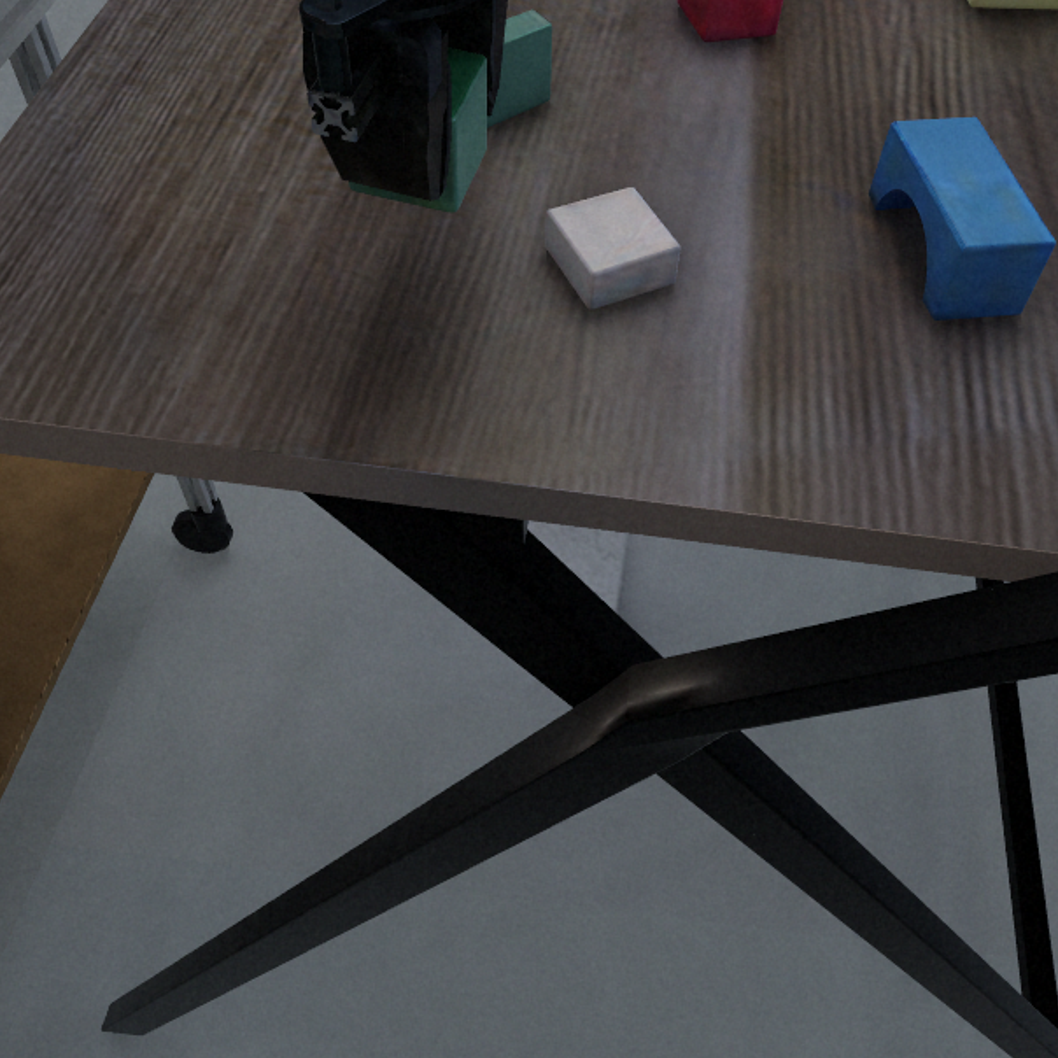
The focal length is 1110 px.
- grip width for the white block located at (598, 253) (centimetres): 3.4
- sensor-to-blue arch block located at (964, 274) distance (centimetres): 31.8
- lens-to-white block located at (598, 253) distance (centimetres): 31.5
